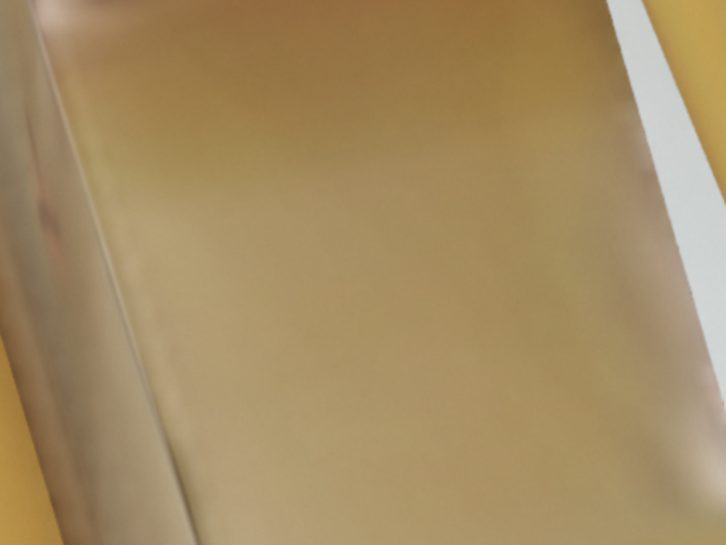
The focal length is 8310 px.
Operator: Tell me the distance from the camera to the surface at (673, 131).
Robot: Approximately 77.8 centimeters.
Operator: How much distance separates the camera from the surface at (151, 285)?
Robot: Approximately 76.9 centimeters.
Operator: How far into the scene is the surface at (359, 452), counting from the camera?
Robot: Approximately 76.1 centimeters.
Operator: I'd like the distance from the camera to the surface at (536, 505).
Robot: Approximately 75.9 centimeters.
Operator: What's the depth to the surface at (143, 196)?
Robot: Approximately 77.4 centimeters.
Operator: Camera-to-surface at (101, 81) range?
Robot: Approximately 78.1 centimeters.
